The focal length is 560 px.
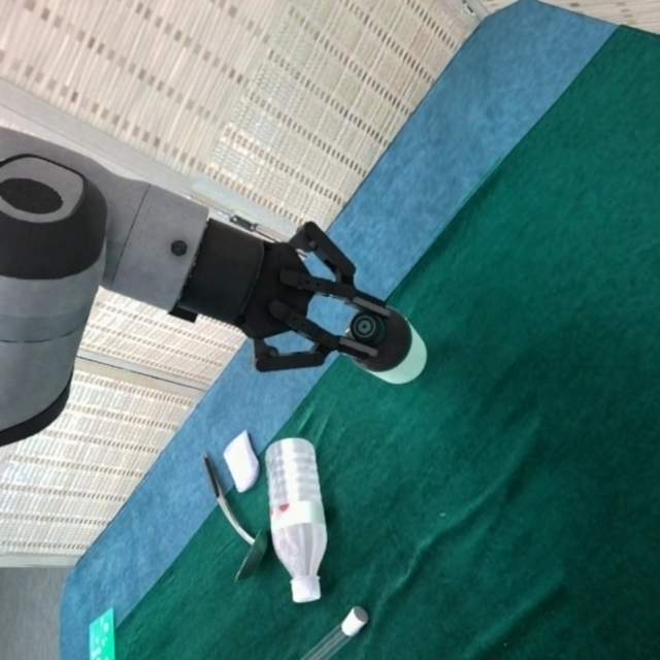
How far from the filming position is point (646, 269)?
1.713ft

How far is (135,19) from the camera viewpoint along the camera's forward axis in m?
0.706

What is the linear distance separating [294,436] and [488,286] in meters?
0.358

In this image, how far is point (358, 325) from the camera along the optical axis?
487 millimetres

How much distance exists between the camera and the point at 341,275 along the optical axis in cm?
47.7

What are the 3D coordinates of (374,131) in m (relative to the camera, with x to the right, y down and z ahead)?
(0.076, -0.336, 0.946)

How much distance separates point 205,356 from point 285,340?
34.3cm

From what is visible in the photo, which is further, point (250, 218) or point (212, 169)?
point (250, 218)

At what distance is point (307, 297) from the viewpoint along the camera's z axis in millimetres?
464

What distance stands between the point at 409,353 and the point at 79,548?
3.674 ft

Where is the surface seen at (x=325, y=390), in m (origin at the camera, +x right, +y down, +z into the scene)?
(-0.007, 0.087, 0.803)

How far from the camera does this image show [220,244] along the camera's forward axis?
41.6 cm

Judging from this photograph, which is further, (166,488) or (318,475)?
(166,488)

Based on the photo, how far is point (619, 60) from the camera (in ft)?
2.007

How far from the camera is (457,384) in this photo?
639mm

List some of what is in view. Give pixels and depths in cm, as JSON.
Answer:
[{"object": "test tube", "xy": [323, 650], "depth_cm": 64.1}, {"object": "green packet", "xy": [103, 650], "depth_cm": 103.2}, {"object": "ladle", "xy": [254, 558], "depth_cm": 74.3}, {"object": "clear plastic bottle", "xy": [295, 457], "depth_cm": 72.9}]

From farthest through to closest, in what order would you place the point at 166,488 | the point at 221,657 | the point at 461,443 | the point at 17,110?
the point at 166,488, the point at 221,657, the point at 17,110, the point at 461,443

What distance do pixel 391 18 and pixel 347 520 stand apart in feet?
2.487
